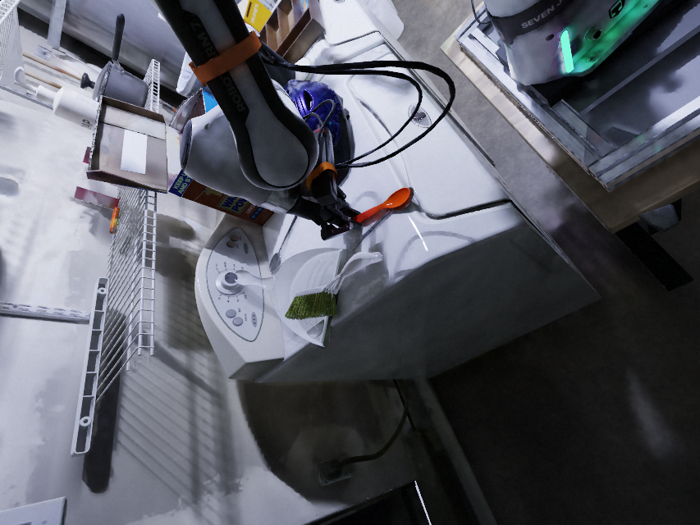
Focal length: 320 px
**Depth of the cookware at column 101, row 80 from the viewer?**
98.4 cm

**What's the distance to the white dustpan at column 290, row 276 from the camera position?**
78.2 cm

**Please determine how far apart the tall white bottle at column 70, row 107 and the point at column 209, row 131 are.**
70.9 cm

